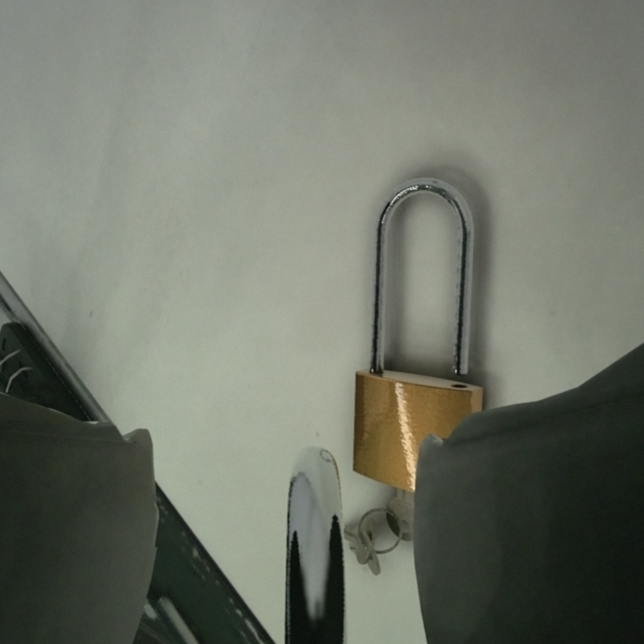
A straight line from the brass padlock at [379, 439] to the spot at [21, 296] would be thirty-six centimetres long.
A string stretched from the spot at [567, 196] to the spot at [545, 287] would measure three centimetres.
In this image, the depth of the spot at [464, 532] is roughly six centimetres.
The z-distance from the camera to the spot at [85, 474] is six centimetres.
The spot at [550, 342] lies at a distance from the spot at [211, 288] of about nineteen centimetres.
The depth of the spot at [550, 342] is twenty-five centimetres.
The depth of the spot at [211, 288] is thirty-seven centimetres.
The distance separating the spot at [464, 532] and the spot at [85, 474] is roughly four centimetres.
